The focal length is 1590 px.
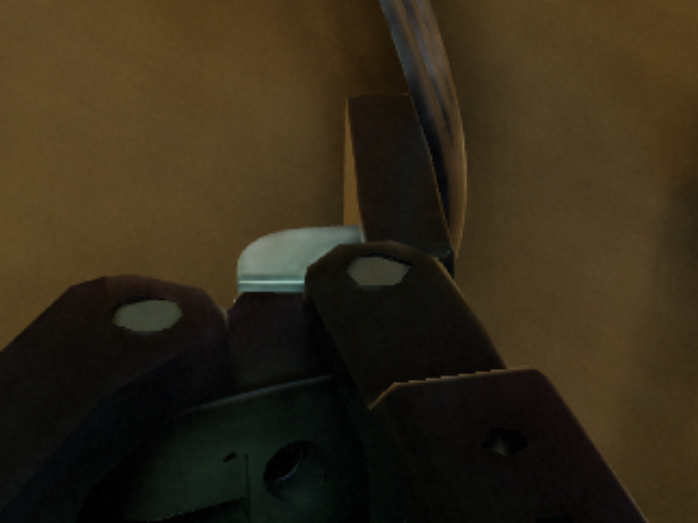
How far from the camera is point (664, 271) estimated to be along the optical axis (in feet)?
0.630

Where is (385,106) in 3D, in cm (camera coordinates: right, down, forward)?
(0.4, -1.6, 16.2)

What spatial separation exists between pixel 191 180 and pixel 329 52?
0.88 inches

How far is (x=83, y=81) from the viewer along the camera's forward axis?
0.580 ft

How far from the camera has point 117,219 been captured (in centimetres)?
18.5

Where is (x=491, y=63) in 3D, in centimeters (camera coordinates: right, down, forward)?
(1.6, -2.2, 17.8)

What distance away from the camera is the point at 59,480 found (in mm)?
103

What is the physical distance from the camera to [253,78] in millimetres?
178

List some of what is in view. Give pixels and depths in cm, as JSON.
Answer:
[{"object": "fork", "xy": [441, 122], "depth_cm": 16.1}]

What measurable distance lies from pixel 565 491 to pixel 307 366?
3.3 cm

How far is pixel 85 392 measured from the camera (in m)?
0.110

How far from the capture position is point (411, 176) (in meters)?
0.148

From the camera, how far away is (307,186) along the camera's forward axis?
0.605ft
